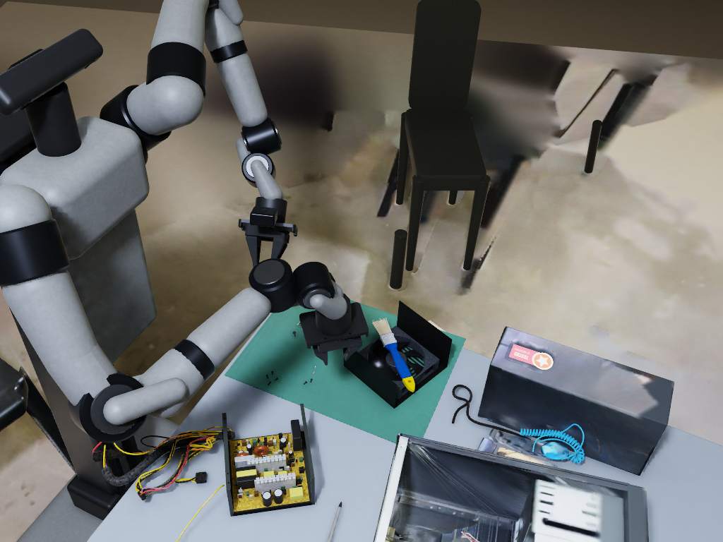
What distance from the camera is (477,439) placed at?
1368 mm

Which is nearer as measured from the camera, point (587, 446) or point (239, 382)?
point (587, 446)

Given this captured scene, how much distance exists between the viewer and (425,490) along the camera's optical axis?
1.249 m

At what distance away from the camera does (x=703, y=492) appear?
130.7cm

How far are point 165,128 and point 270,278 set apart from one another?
285 millimetres

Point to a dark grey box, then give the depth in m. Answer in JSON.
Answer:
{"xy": [560, 384], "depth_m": 1.269}

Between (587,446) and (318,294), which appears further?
(587,446)

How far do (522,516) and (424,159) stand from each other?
149.5 centimetres

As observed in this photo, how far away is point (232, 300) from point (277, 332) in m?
0.473

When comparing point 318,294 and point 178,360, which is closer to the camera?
point 178,360

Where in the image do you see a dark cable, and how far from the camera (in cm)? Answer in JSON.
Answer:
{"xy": [490, 425], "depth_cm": 137.8}

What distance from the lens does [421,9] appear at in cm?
243.2

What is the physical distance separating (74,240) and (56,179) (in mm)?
90

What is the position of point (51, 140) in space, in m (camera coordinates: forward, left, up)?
(1.021, 0.421, 0.177)

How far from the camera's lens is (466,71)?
2596mm

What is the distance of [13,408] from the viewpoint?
173.9cm

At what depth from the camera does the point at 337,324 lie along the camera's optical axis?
1.169m

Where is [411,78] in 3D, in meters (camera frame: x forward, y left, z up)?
(2.603, -0.175, 0.667)

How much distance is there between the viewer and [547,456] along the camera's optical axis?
1308 millimetres
